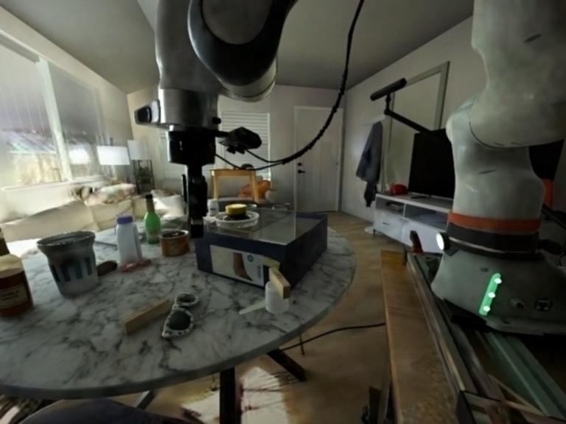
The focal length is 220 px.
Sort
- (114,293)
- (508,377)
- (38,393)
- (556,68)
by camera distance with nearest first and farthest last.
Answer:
(556,68) < (38,393) < (508,377) < (114,293)

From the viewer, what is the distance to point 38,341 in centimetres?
34.8

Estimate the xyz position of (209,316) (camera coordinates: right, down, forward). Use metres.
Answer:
(-0.138, 0.196, 0.405)

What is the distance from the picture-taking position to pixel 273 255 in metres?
0.455

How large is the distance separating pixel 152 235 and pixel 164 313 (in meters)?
0.435

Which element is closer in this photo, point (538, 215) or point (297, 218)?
point (538, 215)

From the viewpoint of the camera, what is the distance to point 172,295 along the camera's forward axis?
1.539 feet

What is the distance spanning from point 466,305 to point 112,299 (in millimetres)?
689

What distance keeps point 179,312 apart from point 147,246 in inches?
18.21

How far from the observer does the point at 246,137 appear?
337 mm

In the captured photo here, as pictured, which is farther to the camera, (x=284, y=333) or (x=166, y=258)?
(x=166, y=258)

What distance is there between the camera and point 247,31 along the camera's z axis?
8.53 inches

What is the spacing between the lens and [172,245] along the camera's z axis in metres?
0.656

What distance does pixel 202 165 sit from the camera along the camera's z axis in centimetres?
33.9

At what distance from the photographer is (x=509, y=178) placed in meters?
0.336

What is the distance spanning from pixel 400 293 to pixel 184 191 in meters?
0.525

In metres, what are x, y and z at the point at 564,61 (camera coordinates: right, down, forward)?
(0.314, -0.168, 0.241)
